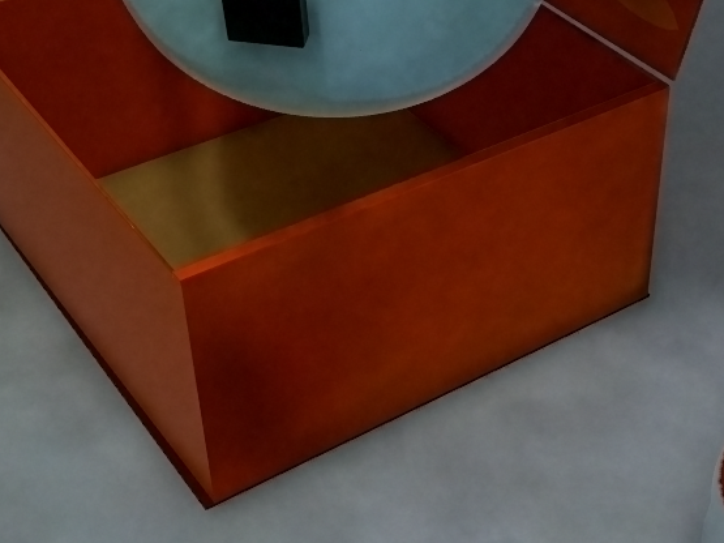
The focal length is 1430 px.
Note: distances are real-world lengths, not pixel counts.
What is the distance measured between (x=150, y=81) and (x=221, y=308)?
222 millimetres

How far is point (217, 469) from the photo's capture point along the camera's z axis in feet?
1.591

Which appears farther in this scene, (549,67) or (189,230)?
(189,230)

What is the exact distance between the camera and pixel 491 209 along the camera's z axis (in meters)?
0.491

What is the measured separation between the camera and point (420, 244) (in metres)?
0.481

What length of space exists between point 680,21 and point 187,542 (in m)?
0.249

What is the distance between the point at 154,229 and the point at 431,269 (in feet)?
0.563

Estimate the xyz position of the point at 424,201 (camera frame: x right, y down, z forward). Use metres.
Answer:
(0.021, -0.023, 0.472)

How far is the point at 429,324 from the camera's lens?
1.659 ft

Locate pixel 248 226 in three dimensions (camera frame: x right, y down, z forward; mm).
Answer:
(-48, -19, 618)

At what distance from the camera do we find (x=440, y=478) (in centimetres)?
50.0

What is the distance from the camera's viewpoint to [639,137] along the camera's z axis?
1.690 ft

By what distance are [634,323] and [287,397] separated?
155 mm

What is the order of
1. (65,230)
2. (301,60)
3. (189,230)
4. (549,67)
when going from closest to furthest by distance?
(301,60) → (65,230) → (549,67) → (189,230)

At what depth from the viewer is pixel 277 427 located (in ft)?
1.608

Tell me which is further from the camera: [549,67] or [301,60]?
[549,67]

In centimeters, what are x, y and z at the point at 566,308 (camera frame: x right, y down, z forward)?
(7.8, 1.4, 54.6)

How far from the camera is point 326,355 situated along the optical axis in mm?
485

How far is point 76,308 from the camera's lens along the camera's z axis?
22.23 inches

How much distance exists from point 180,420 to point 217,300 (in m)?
0.065

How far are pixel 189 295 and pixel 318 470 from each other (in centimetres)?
10.0

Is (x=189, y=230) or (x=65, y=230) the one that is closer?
(x=65, y=230)

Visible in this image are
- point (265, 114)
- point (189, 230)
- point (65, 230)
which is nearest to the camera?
point (65, 230)
